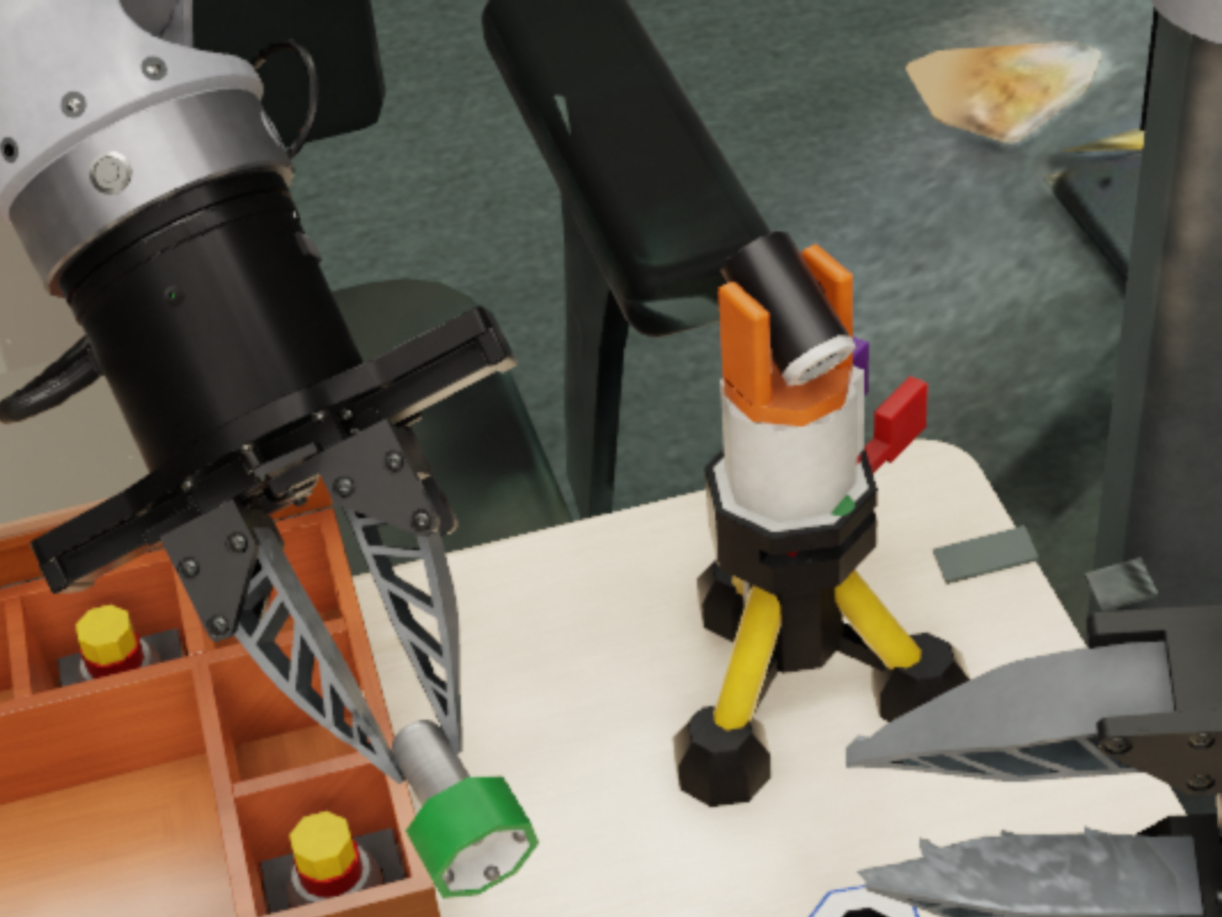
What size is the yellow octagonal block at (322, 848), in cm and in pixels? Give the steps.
Actual span ≈ 2.3 cm
Endpoints: (314, 814), (330, 877)
Apparent span = √((330 − 314)² + (877 − 814)²) = 65 px
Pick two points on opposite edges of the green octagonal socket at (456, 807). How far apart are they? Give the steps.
Actual span ≈ 4.9 cm
Endpoints: (410, 724), (498, 882)
Apparent span = √((498 − 410)² + (882 − 724)²) = 181 px
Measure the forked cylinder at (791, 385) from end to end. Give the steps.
Actual span ≈ 9.9 cm
Endpoints: (788, 231), (795, 519)
Apparent span = √((795 − 788)² + (519 − 231)²) = 288 px
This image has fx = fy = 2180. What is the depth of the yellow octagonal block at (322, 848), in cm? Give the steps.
Depth = focal length × actual span ÷ apparent span = 2180 × 2.3 ÷ 65 = 77.1 cm
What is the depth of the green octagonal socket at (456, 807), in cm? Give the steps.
Depth = focal length × actual span ÷ apparent span = 2180 × 4.9 ÷ 181 = 59.0 cm
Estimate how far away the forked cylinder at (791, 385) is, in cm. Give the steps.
Depth = focal length × actual span ÷ apparent span = 2180 × 9.9 ÷ 288 = 74.9 cm
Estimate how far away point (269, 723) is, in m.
0.839
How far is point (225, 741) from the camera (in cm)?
79.6
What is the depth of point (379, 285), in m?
1.288
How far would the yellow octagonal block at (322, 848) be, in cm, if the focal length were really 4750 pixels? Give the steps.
Depth = focal length × actual span ÷ apparent span = 4750 × 2.3 ÷ 65 = 168.1 cm
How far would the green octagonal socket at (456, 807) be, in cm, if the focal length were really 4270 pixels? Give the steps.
Depth = focal length × actual span ÷ apparent span = 4270 × 4.9 ÷ 181 = 115.6 cm
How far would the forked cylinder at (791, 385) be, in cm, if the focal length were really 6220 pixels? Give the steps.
Depth = focal length × actual span ÷ apparent span = 6220 × 9.9 ÷ 288 = 213.8 cm
